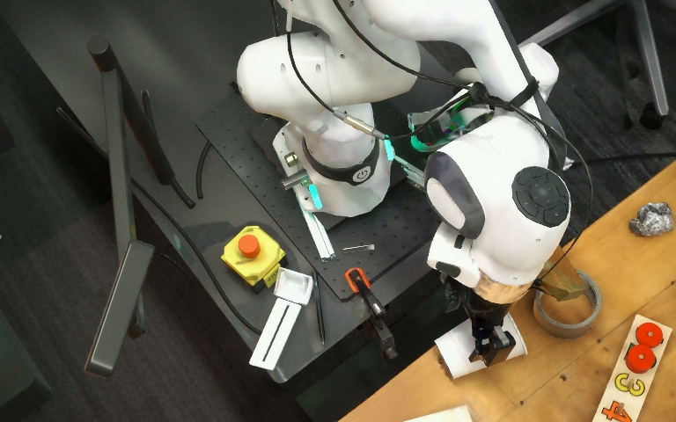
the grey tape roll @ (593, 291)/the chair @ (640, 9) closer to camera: The grey tape roll.
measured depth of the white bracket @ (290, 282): 1.7 m.
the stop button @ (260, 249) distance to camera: 1.6 m.
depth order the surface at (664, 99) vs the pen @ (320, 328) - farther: The surface at (664, 99).
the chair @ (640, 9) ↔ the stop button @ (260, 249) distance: 1.4 m.
